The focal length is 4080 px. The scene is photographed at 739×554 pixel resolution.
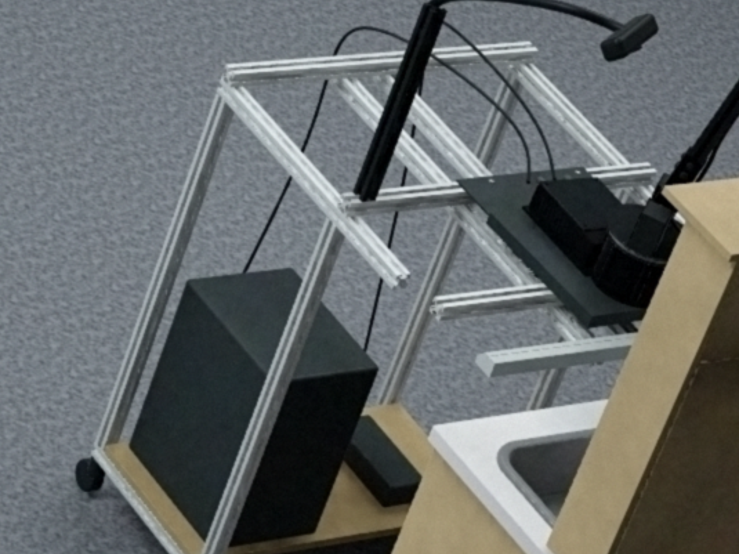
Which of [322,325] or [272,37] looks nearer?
[322,325]

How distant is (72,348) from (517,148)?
3.416 feet

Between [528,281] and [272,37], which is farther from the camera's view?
[272,37]

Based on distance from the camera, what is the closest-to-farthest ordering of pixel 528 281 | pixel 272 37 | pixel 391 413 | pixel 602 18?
pixel 602 18 → pixel 528 281 → pixel 391 413 → pixel 272 37

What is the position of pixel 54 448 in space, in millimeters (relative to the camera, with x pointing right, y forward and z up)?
(-397, 5146, -216)

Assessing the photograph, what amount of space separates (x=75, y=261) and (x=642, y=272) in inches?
47.07

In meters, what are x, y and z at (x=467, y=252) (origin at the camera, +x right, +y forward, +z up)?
(0.140, 5.844, 0.036)

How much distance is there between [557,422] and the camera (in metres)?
4.36

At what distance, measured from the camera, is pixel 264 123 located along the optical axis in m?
4.71

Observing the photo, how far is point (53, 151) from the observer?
18.755 feet

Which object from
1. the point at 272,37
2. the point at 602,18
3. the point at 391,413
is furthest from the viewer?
the point at 272,37

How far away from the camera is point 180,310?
492.3cm

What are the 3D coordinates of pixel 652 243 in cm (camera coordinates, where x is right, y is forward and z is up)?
(31.3, 450.6, 3.7)

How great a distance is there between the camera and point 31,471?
16.702 ft

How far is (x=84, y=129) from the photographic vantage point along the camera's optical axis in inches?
227.98

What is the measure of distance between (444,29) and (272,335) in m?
1.58

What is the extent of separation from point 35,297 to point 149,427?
0.47m

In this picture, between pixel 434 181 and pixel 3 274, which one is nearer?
pixel 434 181

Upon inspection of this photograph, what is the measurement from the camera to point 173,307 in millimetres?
5491

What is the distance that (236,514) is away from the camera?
485.0cm

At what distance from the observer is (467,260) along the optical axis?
582.5 cm

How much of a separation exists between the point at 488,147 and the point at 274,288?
345 mm

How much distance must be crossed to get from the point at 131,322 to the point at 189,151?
18.53 inches
